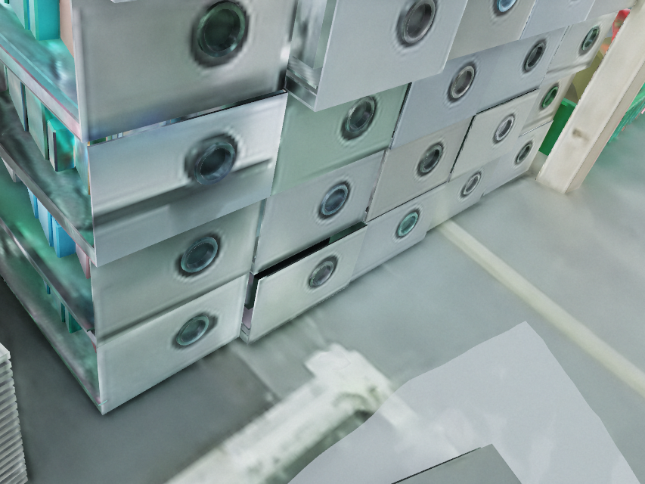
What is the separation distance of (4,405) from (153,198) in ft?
0.391

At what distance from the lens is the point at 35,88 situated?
10.00 inches

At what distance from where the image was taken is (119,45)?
22.5 centimetres

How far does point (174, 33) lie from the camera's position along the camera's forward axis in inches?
9.39

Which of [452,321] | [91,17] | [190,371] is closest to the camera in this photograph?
[91,17]

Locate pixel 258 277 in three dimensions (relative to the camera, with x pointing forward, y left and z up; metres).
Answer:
(0.426, 0.045, -0.025)

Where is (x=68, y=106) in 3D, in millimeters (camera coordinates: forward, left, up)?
(254, 107, 57)

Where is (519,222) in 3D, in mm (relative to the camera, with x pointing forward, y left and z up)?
(617, -203, 20)

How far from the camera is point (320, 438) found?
390 mm

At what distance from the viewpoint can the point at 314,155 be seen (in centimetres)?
35.4

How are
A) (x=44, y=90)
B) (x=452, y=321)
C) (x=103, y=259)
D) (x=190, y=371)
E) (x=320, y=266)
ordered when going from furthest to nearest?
(x=452, y=321)
(x=320, y=266)
(x=190, y=371)
(x=103, y=259)
(x=44, y=90)

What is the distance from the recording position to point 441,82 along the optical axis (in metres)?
0.405

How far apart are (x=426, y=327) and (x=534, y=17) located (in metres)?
0.243

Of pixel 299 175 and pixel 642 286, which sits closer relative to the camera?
pixel 299 175

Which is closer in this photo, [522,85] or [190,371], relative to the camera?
[190,371]

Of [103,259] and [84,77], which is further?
[103,259]

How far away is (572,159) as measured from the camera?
0.653 m

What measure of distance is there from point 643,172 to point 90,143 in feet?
2.271

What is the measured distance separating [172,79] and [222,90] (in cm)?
2.9

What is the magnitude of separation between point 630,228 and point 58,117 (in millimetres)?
600

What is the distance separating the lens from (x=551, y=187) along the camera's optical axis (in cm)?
68.0

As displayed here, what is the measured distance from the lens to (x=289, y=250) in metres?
0.405

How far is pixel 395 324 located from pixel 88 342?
227mm
